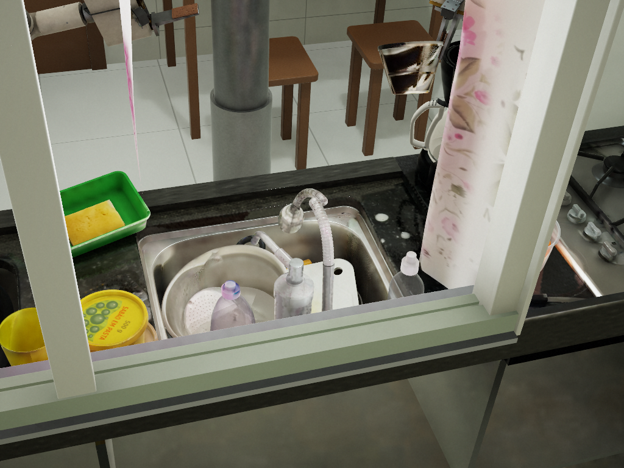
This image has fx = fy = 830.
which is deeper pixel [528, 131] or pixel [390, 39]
pixel [390, 39]
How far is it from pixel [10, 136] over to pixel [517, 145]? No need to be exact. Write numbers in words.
sixty-three centimetres
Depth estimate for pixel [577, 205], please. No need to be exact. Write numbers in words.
one hundred eighty-three centimetres
